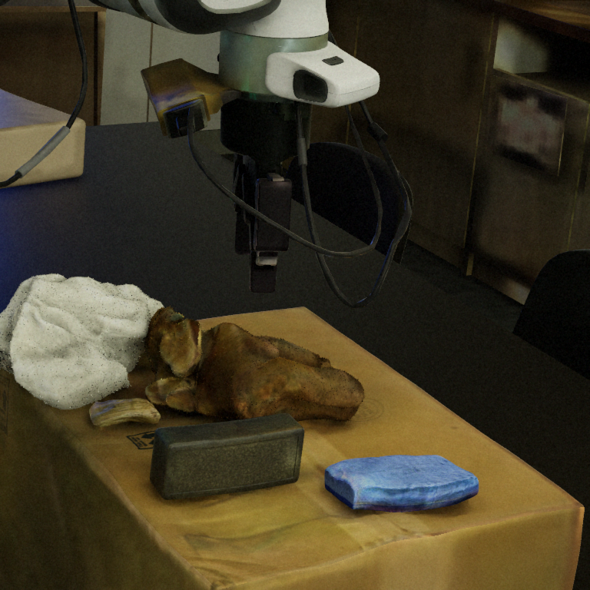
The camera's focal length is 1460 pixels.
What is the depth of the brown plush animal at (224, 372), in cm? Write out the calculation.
Physical size ~ 20.3 cm
Opposite edges: (146, 351), (357, 408)
Apparent size = sqrt((357 - 146)**2 + (408 - 351)**2) = 219 px
Depth = focal length * physical size / apparent size = 1460 * 20.3 / 219 = 135.3 cm
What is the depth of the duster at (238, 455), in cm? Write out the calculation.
Physical size ~ 12.6 cm
Opposite edges: (150, 465), (302, 448)
Apparent size = sqrt((302 - 150)**2 + (465 - 448)**2) = 153 px
Depth = focal length * physical size / apparent size = 1460 * 12.6 / 153 = 120.2 cm
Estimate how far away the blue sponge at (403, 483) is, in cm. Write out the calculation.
Physical size ~ 12.4 cm
Opposite edges: (325, 483), (478, 483)
Apparent size = 478 - 325 = 153 px
Depth = focal length * physical size / apparent size = 1460 * 12.4 / 153 = 118.3 cm
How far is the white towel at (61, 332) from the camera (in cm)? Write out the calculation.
Physical size ~ 13.5 cm
Opposite edges: (5, 309), (137, 364)
Apparent size = sqrt((137 - 5)**2 + (364 - 309)**2) = 143 px
Depth = focal length * physical size / apparent size = 1460 * 13.5 / 143 = 137.8 cm
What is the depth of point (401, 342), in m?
2.18
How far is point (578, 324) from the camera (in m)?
2.39
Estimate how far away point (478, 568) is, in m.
1.19
